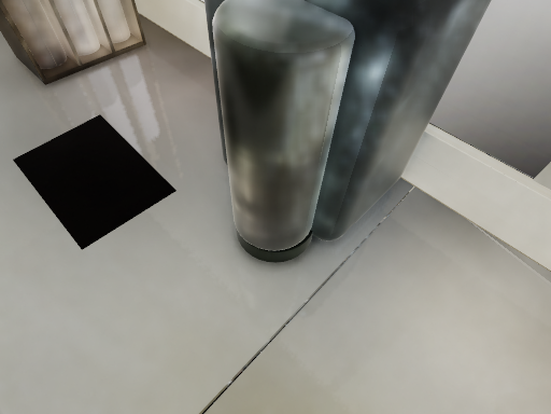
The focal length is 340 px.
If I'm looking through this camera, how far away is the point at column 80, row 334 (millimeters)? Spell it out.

Three hundred ninety-nine millimetres

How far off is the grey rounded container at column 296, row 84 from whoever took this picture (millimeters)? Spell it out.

Two hundred thirty-nine millimetres

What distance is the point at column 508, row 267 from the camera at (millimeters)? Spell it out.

Four hundred seventy-five millimetres

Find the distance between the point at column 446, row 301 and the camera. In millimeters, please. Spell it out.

Four hundred forty-two millimetres

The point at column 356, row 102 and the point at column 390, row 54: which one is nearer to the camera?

The point at column 390, row 54

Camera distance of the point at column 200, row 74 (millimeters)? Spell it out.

Seven hundred twenty-three millimetres

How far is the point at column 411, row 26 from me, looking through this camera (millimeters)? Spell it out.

Two hundred thirty-four millimetres

